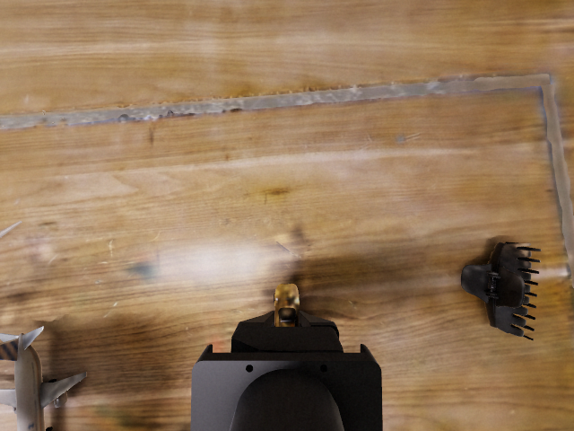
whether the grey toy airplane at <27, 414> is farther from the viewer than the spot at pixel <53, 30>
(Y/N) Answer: N
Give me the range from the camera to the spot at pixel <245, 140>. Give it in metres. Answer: About 0.223 m
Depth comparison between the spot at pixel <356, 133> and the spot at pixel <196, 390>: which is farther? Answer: The spot at pixel <356, 133>
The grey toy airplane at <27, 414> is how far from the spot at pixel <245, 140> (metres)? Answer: About 0.388 m
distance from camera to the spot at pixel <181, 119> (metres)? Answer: About 0.223 m
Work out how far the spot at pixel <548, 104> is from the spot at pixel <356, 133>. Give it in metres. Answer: About 0.272 m
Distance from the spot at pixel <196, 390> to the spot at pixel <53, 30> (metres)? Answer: About 0.452 m
